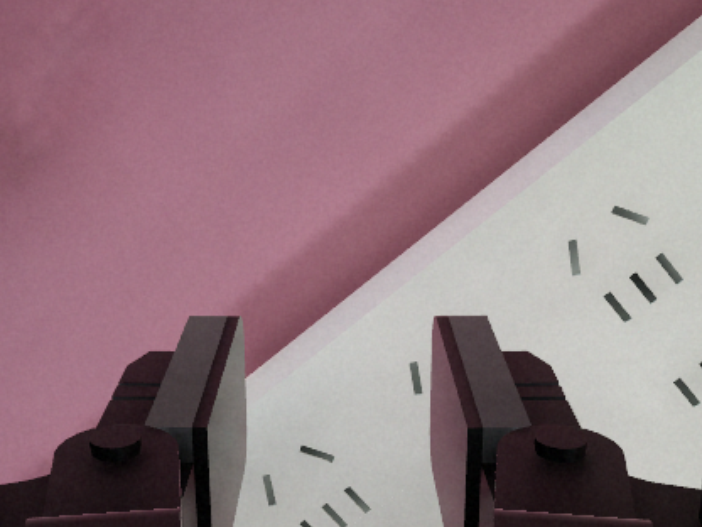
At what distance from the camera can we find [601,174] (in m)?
0.24

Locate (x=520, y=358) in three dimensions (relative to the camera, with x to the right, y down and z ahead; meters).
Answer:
(0.021, 0.012, 0.149)

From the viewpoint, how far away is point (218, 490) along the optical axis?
13.0 cm

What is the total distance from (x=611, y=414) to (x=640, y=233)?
0.04 m

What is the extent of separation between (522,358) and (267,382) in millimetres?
119

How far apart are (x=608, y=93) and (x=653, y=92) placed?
0.02 meters

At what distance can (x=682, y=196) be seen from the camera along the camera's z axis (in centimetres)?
24.3

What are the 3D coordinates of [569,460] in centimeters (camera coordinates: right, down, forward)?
(2.1, 1.8, 11.1)

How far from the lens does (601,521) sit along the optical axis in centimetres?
9.1

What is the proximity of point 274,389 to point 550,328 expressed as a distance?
6.0 centimetres

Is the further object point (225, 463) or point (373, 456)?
point (373, 456)

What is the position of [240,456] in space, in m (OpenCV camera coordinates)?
(-0.014, 0.025, 0.153)

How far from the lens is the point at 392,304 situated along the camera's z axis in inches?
9.80

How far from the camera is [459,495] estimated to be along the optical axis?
12.8 centimetres

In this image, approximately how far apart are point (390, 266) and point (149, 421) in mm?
149

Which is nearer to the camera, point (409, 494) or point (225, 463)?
point (225, 463)

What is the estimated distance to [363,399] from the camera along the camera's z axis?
0.837ft

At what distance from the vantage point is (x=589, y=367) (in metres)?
0.25

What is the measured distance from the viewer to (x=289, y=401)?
255mm

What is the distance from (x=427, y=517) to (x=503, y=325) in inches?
1.90

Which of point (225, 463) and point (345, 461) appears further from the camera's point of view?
point (345, 461)
